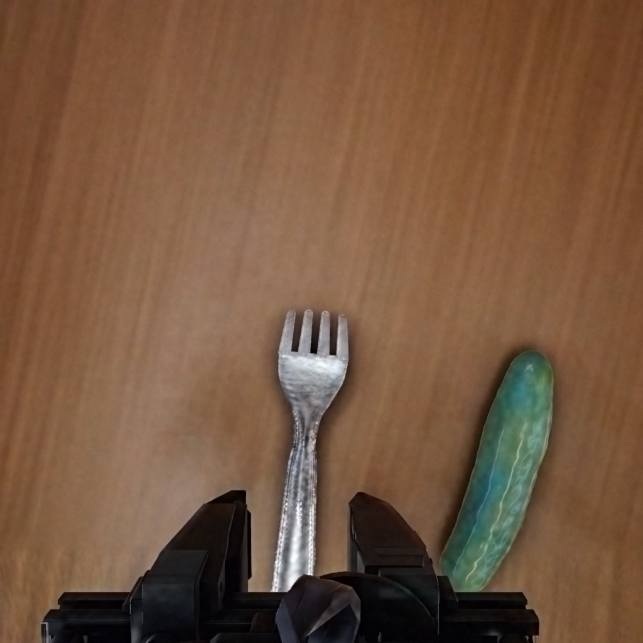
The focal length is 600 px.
- Determine whether the gripper is lined up with the green cucumber at (507, 497) to a tolerance of 31mm.
= no
- Estimate the distance from the fingertips to the grey fork at (297, 377). Give it in mm. Digits only.
= 45
- Determine the left-right offset of the spot at (630, 137) from the fingertips. Give it in mm. Digits only. Positive means right.
= +102
- Q: how far are the fingertips from the spot at (19, 160), in mm? Digits only.
= 143
- Suppose you drive the end effector forward by 10mm. Would you still come up short of the spot at (160, 266)?
= yes
- The spot at (160, 266) is the target. How far do I shift sideways and vertically to align, in mm? Digits only. Use signs: + is right and down.
= [-45, -74]
- gripper cam: up or down to line up with the spot at (630, 137)?
= up
